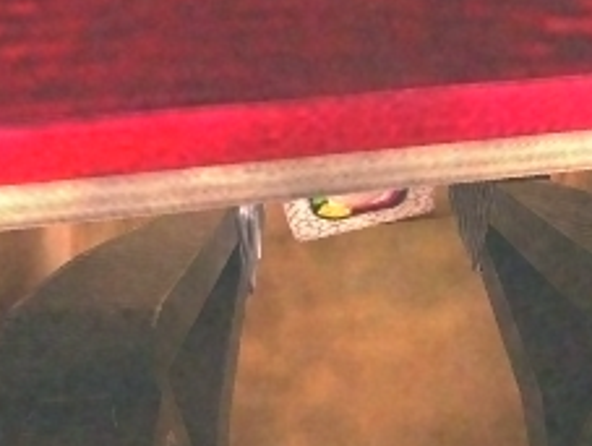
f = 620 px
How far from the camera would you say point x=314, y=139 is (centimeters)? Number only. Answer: 4.8
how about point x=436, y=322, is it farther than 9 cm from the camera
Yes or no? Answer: Yes
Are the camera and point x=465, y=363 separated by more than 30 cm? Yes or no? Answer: No
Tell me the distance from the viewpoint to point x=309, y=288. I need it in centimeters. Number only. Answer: 18.0
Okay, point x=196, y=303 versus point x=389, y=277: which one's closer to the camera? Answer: point x=196, y=303
